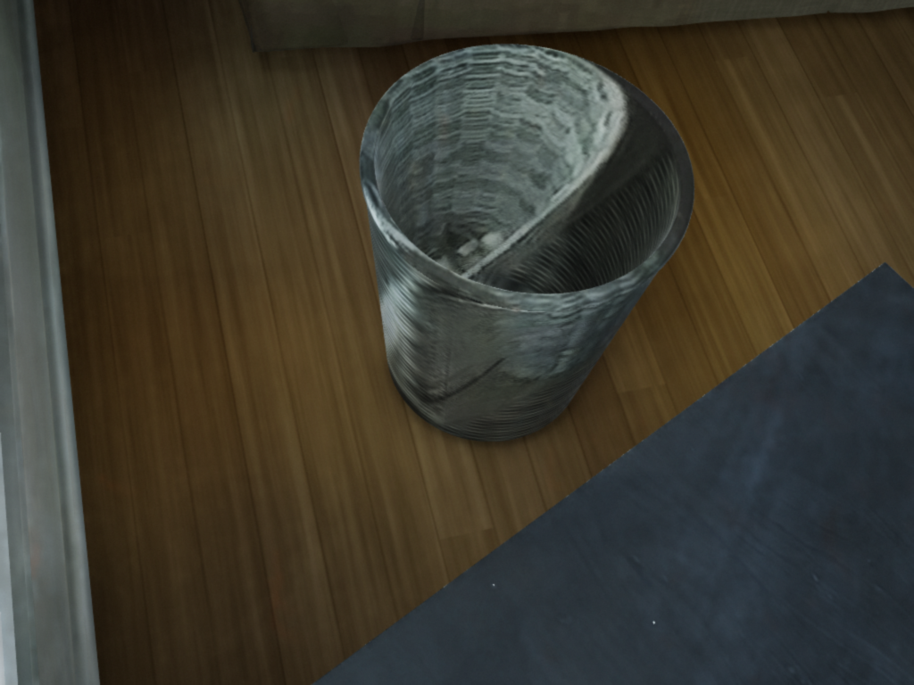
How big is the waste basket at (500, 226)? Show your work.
Actual size ≈ 35.7 cm
Edge pixels: (390, 372), (603, 67)
Size in pixels = √((603 − 390)² + (372 − 67)²) = 372 px
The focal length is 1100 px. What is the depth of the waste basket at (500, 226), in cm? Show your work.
Distance = focal length × actual size ÷ size in pixels = 1100 × 35.7 ÷ 372 = 105.6 cm
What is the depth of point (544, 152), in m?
1.064
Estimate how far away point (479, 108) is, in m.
1.018
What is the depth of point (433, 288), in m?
0.870
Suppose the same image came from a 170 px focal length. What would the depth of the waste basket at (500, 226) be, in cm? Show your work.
Distance = focal length × actual size ÷ size in pixels = 170 × 35.7 ÷ 372 = 16.3 cm
